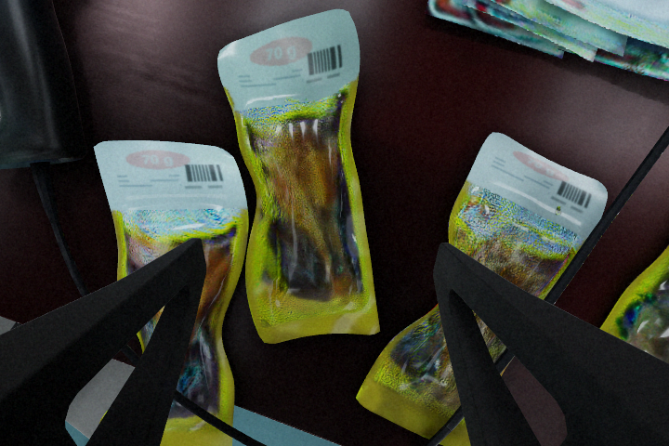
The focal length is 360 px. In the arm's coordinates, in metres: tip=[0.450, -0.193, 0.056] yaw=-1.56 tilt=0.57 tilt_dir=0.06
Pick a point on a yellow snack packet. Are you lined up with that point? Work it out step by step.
Yellow snack packet: pixel (307, 181)
Spot straight below the gripper: (324, 233)
Error right in the image ~ -0.011 m
Error up in the image ~ 0.028 m
Image right, in the arm's axes = (cos(yaw), sin(yaw)) = (cos(-1.56), sin(-1.56)) = (0.011, -1.000)
Image up, in the arm's axes = (-sin(yaw), cos(yaw)) = (1.000, 0.011)
Move = error right * image right + error up * image up = -0.011 * (0.011, -1.000) + 0.028 * (1.000, 0.011) = (0.028, 0.011) m
Goal = tip + move = (0.450, -0.193) + (0.028, 0.011) = (0.478, -0.182) m
Distance to move = sqrt(0.028**2 + 0.011**2) = 0.030 m
Lined up (within 0.02 m)? 0.030 >= 0.02, so no
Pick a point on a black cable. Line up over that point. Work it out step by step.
Black cable: pixel (641, 175)
Spot straight below the gripper: (324, 233)
Error right in the image ~ 0.143 m
Error up in the image ~ 0.033 m
Image right, in the arm's axes = (cos(yaw), sin(yaw)) = (cos(-1.56), sin(-1.56)) = (0.011, -1.000)
Image up, in the arm's axes = (-sin(yaw), cos(yaw)) = (1.000, 0.011)
Move = error right * image right + error up * image up = 0.143 * (0.011, -1.000) + 0.033 * (1.000, 0.011) = (0.035, -0.143) m
Goal = tip + move = (0.450, -0.193) + (0.035, -0.143) = (0.485, -0.336) m
Distance to move = sqrt(0.035**2 + (-0.143)**2) = 0.147 m
Already lined up (within 0.02 m)? 0.147 >= 0.02, so no
